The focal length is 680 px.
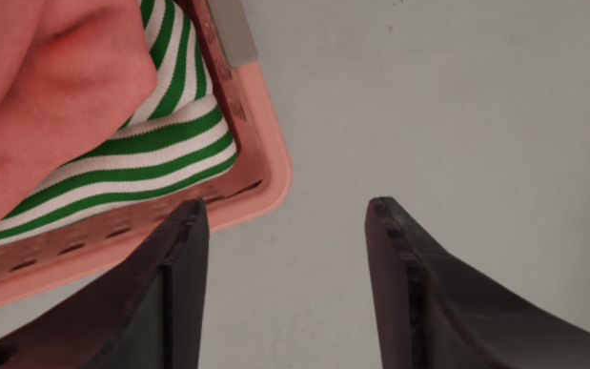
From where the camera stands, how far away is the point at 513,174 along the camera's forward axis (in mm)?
353

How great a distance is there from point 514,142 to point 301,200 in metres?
0.114

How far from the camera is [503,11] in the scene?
34.2 centimetres

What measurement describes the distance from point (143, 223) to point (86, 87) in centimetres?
6.7

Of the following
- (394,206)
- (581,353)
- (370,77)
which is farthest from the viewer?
(370,77)

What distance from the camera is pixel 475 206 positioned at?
1.156 ft

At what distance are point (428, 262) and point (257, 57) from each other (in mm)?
152

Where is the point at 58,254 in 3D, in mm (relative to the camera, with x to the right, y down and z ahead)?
(-88, 26, 253)

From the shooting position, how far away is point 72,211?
0.244m

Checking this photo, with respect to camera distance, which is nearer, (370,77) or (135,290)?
(135,290)

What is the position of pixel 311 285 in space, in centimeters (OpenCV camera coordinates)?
(0.8, 5.1, 34.7)

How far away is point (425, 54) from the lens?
339 millimetres

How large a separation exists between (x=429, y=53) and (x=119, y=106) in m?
0.178

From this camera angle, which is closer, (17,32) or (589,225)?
(17,32)

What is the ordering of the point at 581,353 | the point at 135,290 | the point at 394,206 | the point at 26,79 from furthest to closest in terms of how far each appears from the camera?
1. the point at 26,79
2. the point at 394,206
3. the point at 135,290
4. the point at 581,353

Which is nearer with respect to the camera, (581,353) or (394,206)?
(581,353)

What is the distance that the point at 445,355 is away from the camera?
88mm

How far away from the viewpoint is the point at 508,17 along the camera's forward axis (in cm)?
34.2

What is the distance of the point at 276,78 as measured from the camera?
332 mm

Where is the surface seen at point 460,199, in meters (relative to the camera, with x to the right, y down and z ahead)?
(0.086, 0.008, 0.351)

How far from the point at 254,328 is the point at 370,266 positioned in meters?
0.211

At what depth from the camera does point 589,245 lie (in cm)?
36.3

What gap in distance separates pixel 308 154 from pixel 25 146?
15.6 cm
